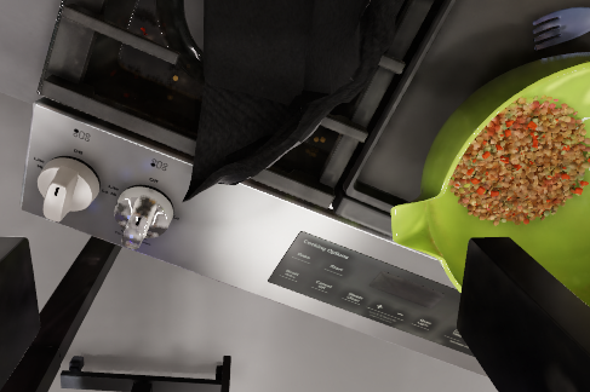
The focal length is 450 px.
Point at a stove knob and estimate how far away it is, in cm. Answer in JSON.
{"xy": [66, 178], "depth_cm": 37.1}
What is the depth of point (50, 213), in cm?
37.8
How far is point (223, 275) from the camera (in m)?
0.451
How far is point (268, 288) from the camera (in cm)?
45.4
